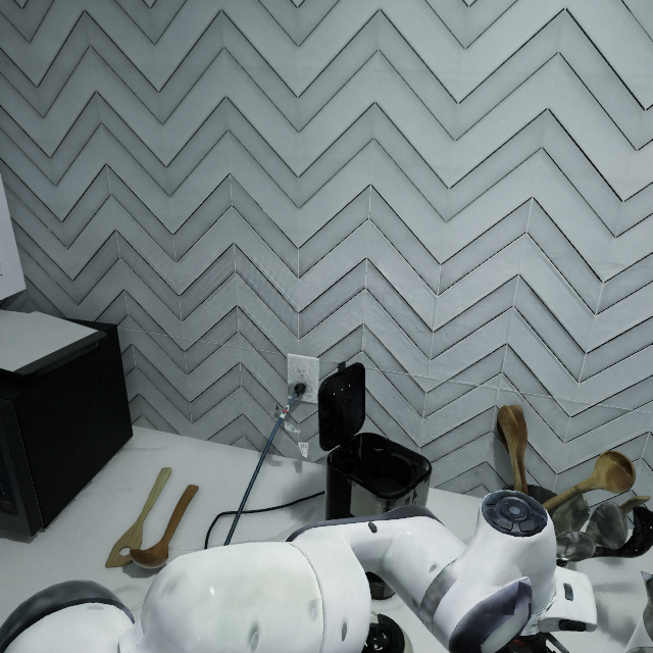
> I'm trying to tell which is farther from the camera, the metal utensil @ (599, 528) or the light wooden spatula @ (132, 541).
the light wooden spatula
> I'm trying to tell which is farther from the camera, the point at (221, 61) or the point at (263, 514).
the point at (263, 514)
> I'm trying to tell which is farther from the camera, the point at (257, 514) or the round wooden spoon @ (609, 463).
the point at (257, 514)
